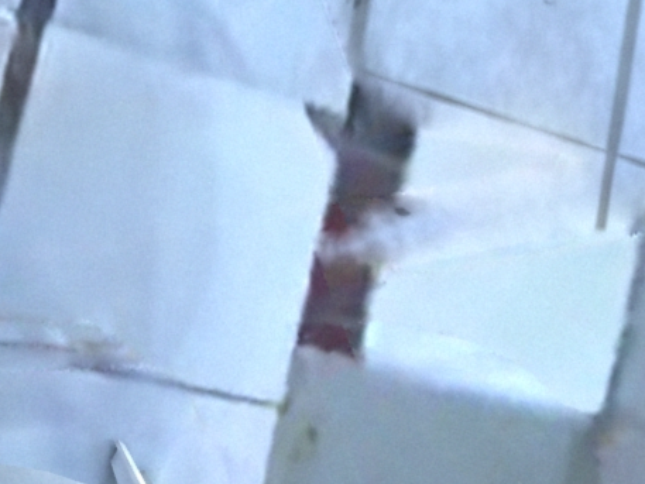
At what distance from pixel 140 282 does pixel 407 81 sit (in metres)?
0.354

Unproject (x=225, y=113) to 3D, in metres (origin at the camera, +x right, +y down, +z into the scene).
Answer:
(-0.095, -0.126, 1.059)

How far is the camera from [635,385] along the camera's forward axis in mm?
1203

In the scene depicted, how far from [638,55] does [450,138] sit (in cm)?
27.4

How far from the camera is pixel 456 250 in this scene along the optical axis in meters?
1.137

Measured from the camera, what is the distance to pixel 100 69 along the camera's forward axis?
3.344 ft

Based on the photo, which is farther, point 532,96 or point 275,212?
point 532,96

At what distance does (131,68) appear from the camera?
1030mm

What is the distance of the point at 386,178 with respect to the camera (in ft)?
3.658

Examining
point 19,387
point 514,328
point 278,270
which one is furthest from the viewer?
point 514,328

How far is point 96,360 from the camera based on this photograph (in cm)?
99.4

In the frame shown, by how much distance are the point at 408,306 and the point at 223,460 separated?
24.6cm

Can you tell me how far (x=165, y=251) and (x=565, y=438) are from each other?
1.580 feet

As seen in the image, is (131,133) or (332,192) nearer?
(131,133)

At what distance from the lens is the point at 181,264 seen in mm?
1030

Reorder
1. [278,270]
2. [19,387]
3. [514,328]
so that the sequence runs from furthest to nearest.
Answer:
[514,328] → [278,270] → [19,387]

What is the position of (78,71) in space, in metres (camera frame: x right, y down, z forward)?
(-0.227, -0.159, 1.012)

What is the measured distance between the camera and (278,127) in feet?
3.536

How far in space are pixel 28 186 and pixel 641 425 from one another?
0.710 meters

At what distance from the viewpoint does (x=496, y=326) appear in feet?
3.760

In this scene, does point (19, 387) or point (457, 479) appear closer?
point (19, 387)

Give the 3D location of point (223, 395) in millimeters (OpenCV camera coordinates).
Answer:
(-95, 147, 1033)

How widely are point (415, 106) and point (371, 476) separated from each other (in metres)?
0.386
